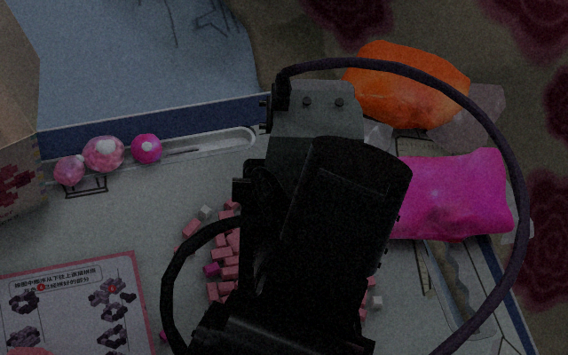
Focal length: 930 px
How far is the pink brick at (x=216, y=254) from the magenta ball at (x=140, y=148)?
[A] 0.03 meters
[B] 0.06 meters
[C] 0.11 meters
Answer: [C] 0.11 meters
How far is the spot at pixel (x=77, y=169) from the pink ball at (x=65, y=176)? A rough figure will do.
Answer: 0.01 meters.
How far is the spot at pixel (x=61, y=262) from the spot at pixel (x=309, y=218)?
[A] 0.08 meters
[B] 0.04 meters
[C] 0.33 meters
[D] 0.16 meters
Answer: [C] 0.33 meters
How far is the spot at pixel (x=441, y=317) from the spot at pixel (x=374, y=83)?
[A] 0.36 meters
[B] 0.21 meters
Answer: [B] 0.21 meters
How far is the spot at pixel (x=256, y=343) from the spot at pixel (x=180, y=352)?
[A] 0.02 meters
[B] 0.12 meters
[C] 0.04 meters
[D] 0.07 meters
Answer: [C] 0.04 meters
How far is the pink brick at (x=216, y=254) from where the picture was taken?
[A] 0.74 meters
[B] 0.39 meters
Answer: [A] 0.74 meters
